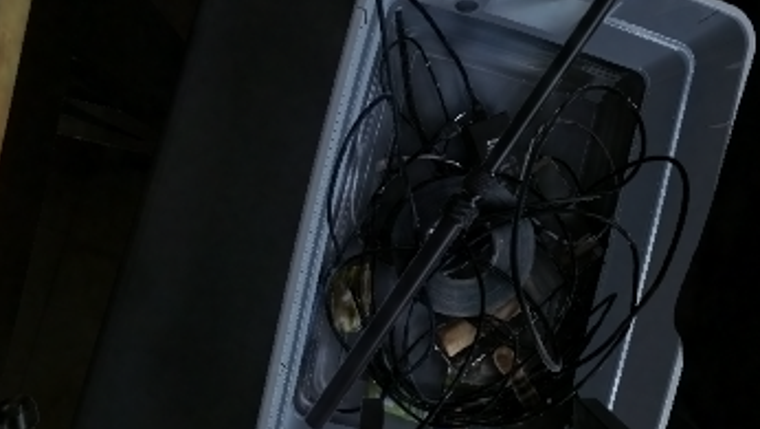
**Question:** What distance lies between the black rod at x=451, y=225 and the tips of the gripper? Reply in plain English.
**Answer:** The separation between the fingertips and the black rod at x=451, y=225 measures 32.1 cm.

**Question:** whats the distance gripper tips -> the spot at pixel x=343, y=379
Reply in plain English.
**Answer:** The distance from the fingertips to the spot at pixel x=343, y=379 is 35.1 cm.

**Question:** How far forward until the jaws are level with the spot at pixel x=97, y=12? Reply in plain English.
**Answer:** The spot at pixel x=97, y=12 lies ahead of the gripper tips, along the gripper axis, by 22.9 cm.

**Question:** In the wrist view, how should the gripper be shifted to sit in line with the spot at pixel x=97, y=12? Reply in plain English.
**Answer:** To face the spot at pixel x=97, y=12 head-on, the hand should translate 25.8 cm to the left and 22.2 cm up.

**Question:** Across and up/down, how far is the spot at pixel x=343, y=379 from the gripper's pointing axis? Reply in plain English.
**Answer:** The sideways and vertical offset from the gripper's axis to the spot at pixel x=343, y=379 is 7.3 cm to the left and 11.7 cm down.

